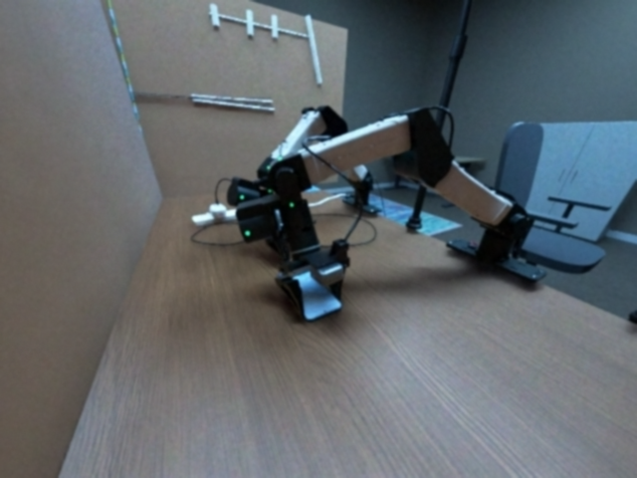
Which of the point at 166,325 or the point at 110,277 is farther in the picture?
the point at 110,277

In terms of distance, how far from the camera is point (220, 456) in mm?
219

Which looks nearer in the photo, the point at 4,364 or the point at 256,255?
the point at 4,364

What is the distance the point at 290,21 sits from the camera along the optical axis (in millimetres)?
1012

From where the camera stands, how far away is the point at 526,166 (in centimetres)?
134.5

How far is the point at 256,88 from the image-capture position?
1052 millimetres

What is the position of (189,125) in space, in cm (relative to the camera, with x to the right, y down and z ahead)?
(-59.0, -51.7, 98.6)

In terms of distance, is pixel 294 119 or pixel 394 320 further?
pixel 294 119

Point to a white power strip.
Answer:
(204, 218)

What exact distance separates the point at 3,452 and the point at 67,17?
2.467 feet

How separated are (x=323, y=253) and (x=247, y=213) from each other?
0.482 feet

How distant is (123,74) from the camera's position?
82.7cm

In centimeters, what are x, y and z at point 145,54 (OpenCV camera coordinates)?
(-66.9, -71.5, 83.4)

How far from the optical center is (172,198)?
104.5 centimetres

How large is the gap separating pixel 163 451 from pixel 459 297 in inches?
20.21

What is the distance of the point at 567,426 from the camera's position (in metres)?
0.249

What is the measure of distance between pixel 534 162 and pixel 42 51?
2126mm

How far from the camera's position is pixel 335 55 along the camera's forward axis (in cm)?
116.8
